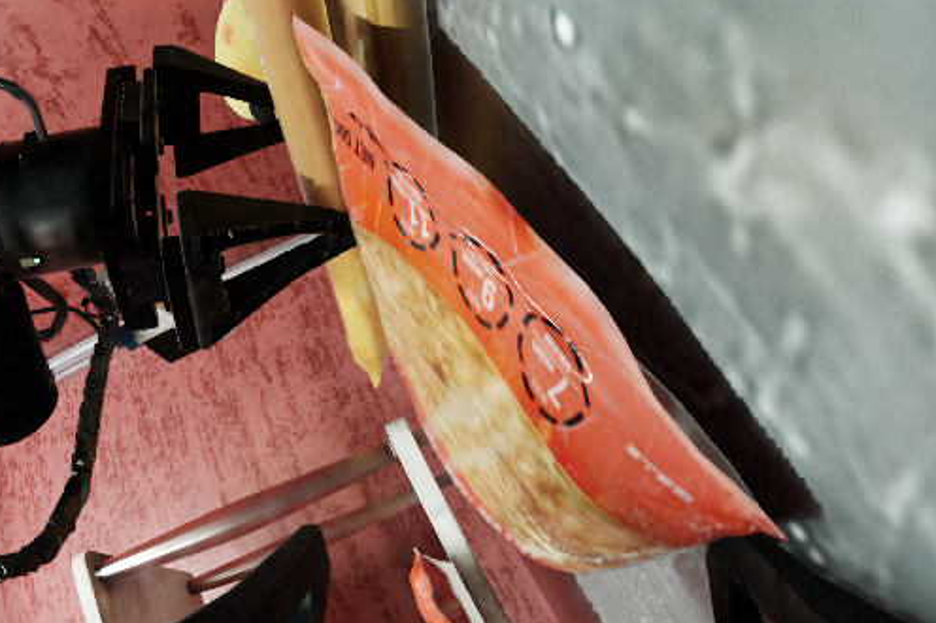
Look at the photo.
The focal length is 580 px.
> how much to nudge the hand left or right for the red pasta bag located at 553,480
right by 1 centimetre
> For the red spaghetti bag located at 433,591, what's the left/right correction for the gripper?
left by 4 centimetres
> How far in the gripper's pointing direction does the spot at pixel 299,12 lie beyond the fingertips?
8 centimetres
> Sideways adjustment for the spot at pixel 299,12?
left by 6 centimetres
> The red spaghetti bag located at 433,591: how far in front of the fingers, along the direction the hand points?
11 centimetres
